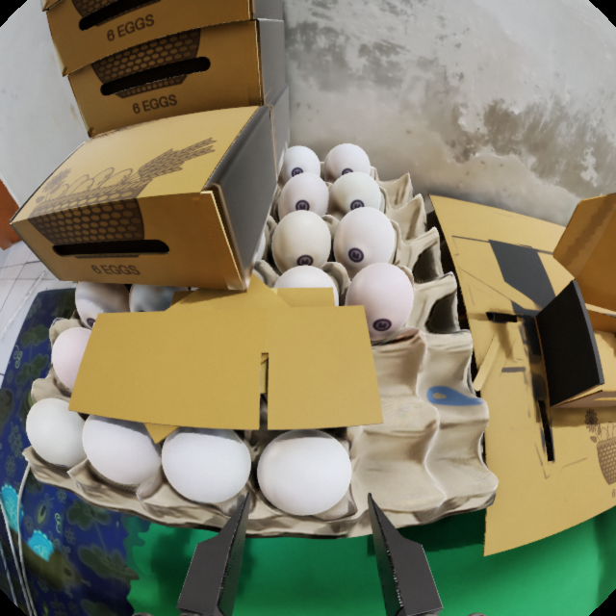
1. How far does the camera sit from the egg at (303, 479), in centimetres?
About 9.7 cm
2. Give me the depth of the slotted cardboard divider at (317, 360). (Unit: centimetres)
About 11.8 cm
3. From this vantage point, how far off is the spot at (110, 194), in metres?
About 0.095 m
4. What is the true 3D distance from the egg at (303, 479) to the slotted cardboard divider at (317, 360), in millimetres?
About 49 mm
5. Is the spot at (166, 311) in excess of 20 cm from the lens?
Nope
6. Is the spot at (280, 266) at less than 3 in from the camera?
Nope
